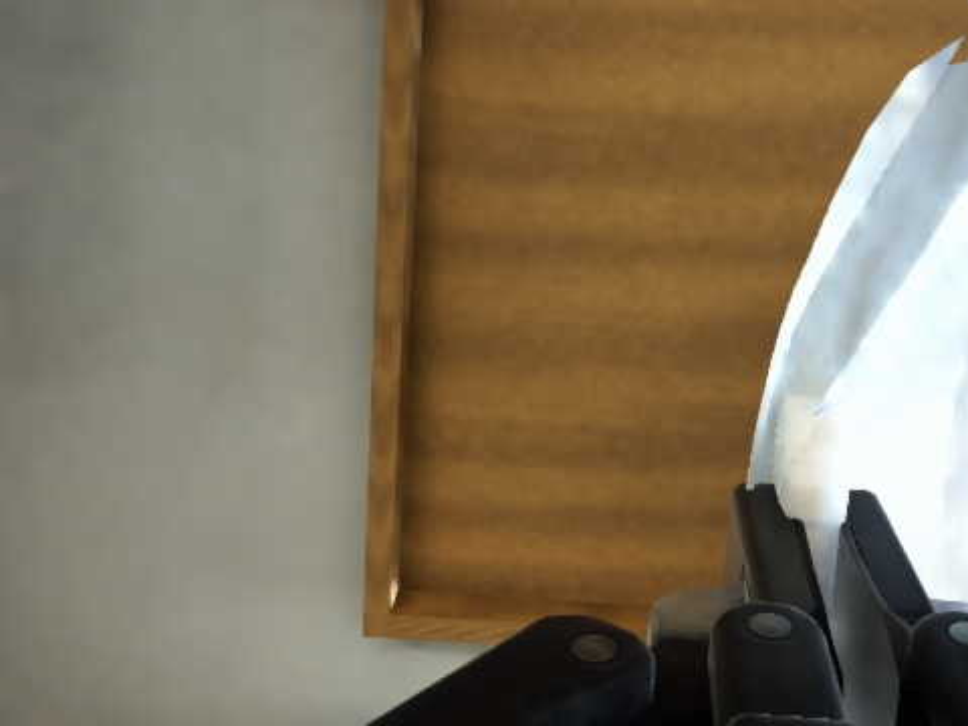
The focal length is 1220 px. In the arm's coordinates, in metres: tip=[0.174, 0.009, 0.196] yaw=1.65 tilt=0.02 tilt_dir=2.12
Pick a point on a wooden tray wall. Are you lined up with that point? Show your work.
Wooden tray wall: at (378, 589)
Where the gripper would land: (683, 256)
Offset right in the image ~ -0.088 m
Offset up in the image ~ -0.105 m
Image right, in the arm's axes = (cos(yaw), sin(yaw)) = (cos(1.65), sin(1.65)) = (-0.079, 0.997)
Image up, in the arm's axes = (-sin(yaw), cos(yaw)) = (-0.997, -0.079)
Move = offset right * image right + offset up * image up = -0.088 * (-0.079, 0.997) + (-0.105) * (-0.997, -0.079) = (0.112, -0.079) m
Goal = tip + move = (0.174, 0.009) + (0.112, -0.079) = (0.286, -0.070) m
Distance to move = sqrt(0.112**2 + (-0.079)**2) = 0.137 m
Lined up (within 0.02 m)? 0.137 >= 0.02, so no
